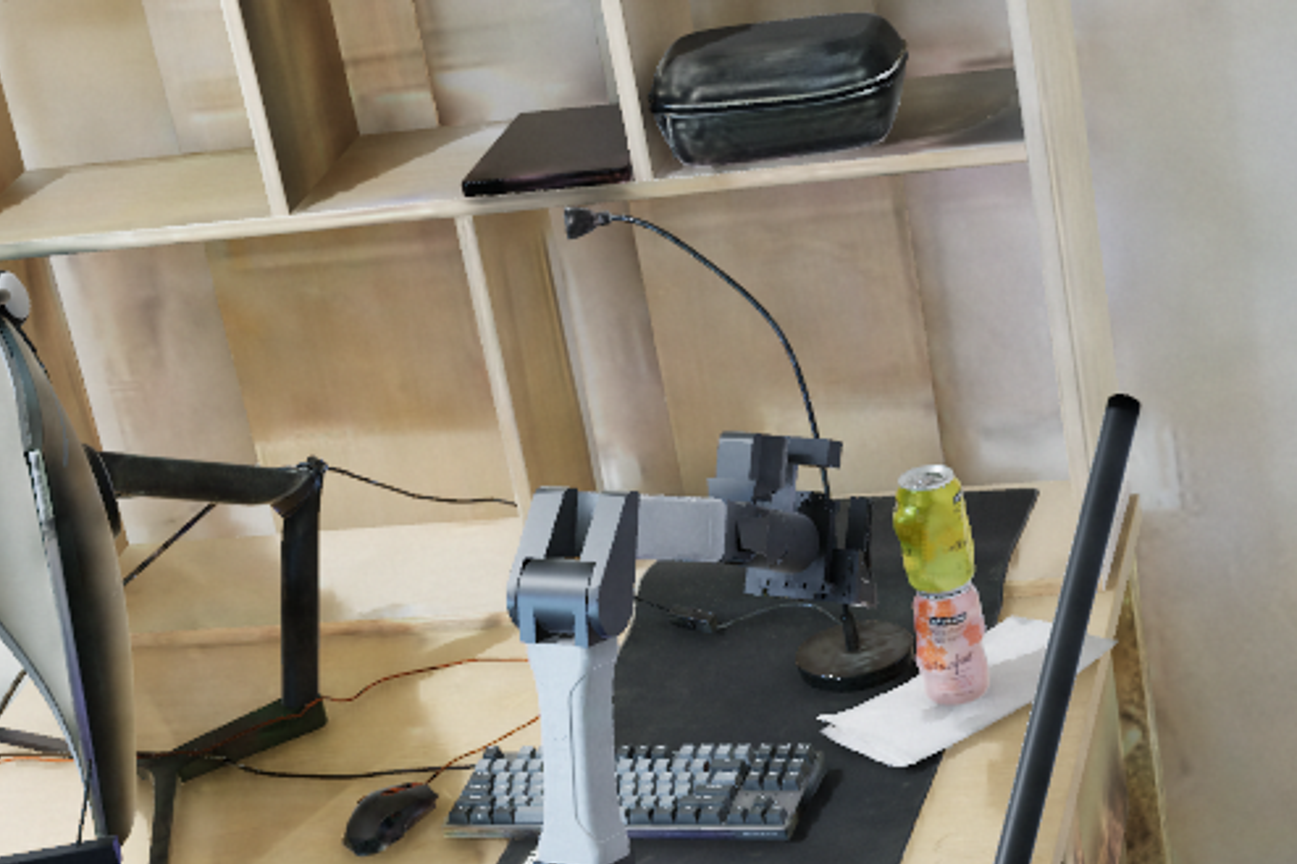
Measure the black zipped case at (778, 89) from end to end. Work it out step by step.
Real span ~ 25.4 cm
Opposite edges: (651, 104), (905, 76)
Span in the image = sqrt((905 - 651)**2 + (104 - 76)**2) = 256 px
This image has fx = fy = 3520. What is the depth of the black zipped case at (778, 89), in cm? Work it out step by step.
Distance = focal length * real span / span in the image = 3520 * 25.4 / 256 = 349.2 cm
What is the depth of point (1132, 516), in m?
3.81
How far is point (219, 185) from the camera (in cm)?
380.3
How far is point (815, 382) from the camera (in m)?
3.89
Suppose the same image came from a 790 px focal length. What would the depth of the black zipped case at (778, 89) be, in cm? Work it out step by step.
Distance = focal length * real span / span in the image = 790 * 25.4 / 256 = 78.4 cm
